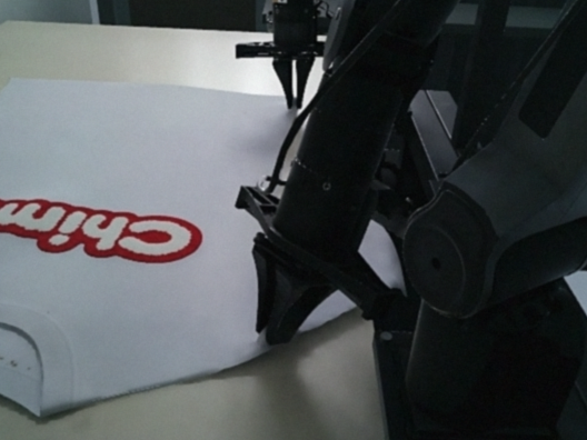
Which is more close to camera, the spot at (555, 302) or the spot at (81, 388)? the spot at (555, 302)
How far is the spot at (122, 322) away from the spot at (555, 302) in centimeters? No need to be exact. 32 centimetres
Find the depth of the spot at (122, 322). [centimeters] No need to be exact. 48 centimetres
